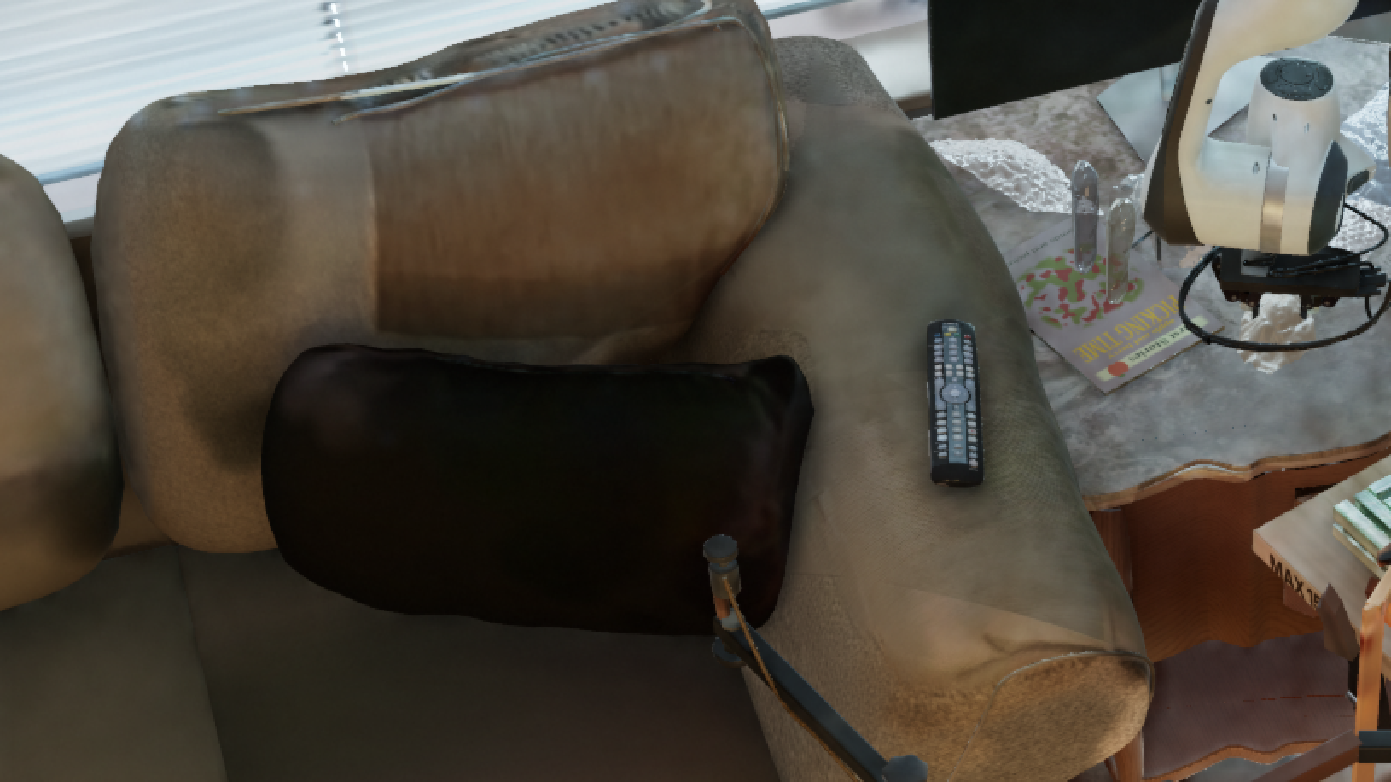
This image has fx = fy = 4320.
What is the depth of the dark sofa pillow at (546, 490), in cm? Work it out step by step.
Actual size ~ 50.8 cm
Endpoints: (261, 483), (794, 497)
Size in the image = sqrt((794 - 261)**2 + (497 - 483)**2) = 533 px
Depth = focal length * actual size / size in the image = 4320 * 50.8 / 533 = 411.7 cm
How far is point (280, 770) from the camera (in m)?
4.14
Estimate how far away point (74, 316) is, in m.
4.15
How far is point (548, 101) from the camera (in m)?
4.20
